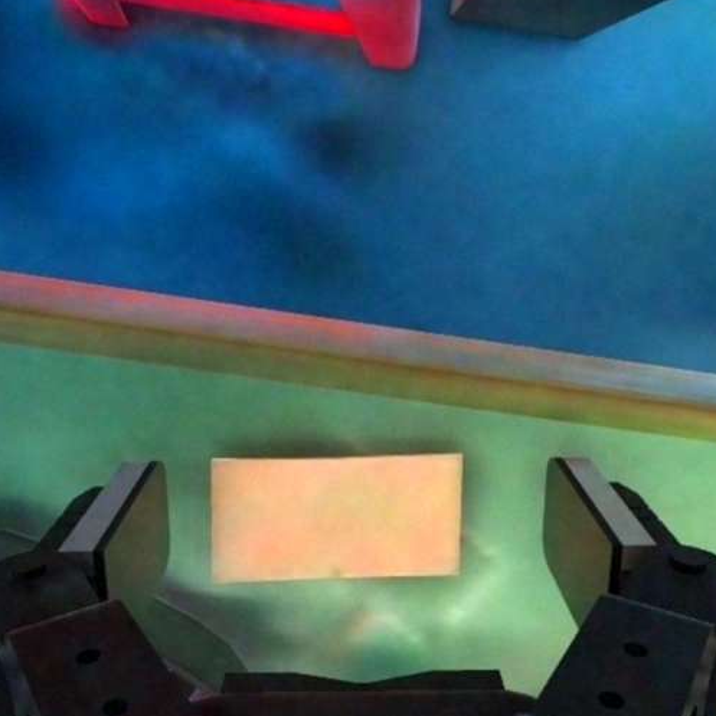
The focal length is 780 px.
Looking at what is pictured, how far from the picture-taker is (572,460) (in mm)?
145

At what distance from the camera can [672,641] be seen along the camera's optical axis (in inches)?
3.22

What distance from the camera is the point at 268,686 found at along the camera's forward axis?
86 millimetres

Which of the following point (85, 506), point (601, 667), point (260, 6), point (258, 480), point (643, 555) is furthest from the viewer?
point (260, 6)

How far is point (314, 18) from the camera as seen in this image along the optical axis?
27.03 inches

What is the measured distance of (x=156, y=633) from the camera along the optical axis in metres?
0.16

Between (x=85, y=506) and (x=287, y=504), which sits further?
(x=287, y=504)

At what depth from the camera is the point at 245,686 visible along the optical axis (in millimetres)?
86

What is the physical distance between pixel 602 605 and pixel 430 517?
0.07 m

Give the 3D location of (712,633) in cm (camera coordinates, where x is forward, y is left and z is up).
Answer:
(8.6, -3.9, -3.0)

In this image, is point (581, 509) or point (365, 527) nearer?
point (581, 509)

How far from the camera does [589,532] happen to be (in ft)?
0.41

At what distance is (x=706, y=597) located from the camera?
3.89 inches

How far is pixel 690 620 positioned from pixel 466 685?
0.03m

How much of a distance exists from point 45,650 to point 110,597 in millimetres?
35

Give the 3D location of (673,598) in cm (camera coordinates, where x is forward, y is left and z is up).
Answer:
(9.9, -4.0, -3.0)

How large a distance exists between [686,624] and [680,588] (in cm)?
1.7

